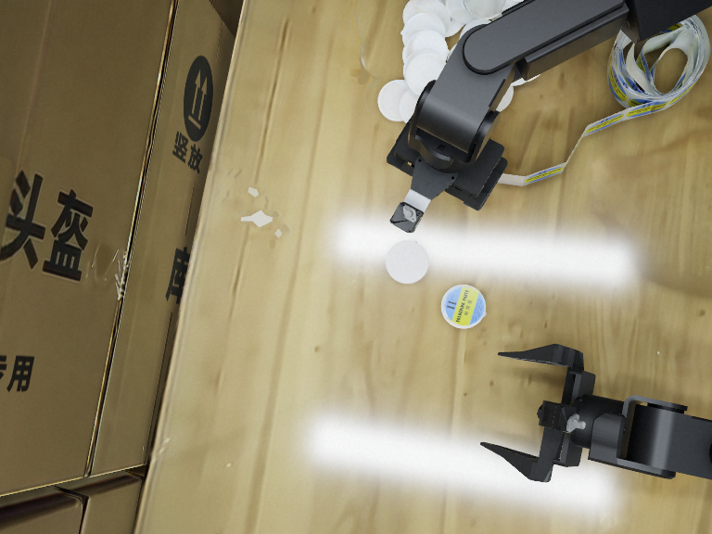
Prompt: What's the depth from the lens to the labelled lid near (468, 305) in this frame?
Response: The scene depth at the labelled lid near (468, 305) is 103.8 centimetres.

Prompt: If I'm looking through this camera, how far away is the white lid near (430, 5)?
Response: From the look of it, the white lid near (430, 5) is 106.9 centimetres from the camera.

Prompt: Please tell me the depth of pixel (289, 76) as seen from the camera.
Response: The depth of pixel (289, 76) is 111.7 centimetres.

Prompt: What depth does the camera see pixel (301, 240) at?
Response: Pixel (301, 240) has a depth from the camera of 108.6 centimetres.

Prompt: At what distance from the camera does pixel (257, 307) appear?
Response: The distance from the camera to pixel (257, 307) is 108.3 centimetres.

